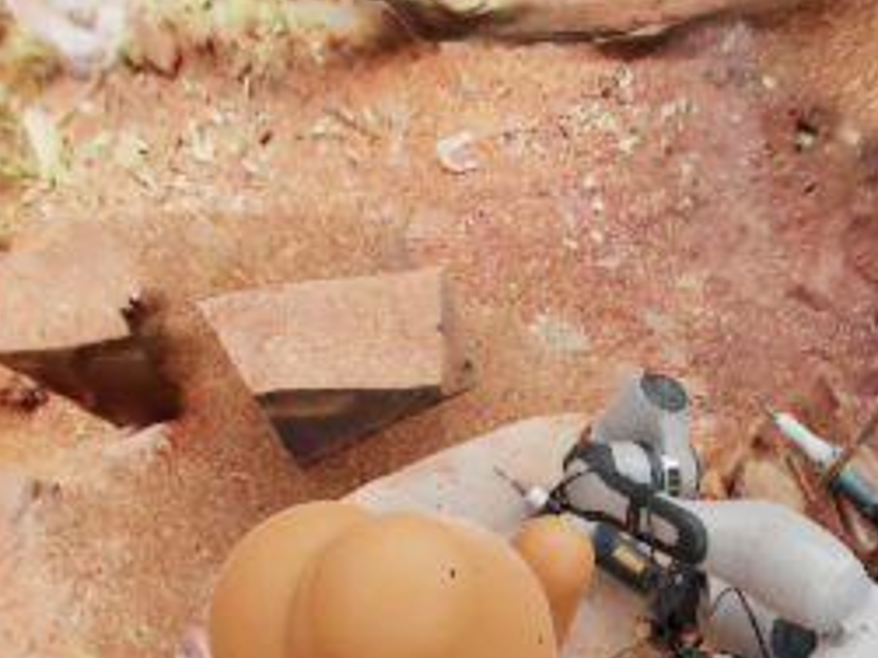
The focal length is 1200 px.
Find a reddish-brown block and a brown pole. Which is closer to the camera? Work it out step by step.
Reddish-brown block: pixel (299, 369), depth ≈ 199.8 cm
Brown pole: pixel (869, 428), depth ≈ 179.7 cm
Comparison: 179.7 < 199.8
Answer: brown pole
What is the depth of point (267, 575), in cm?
98.5
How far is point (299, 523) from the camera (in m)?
1.022
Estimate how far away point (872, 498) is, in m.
2.085
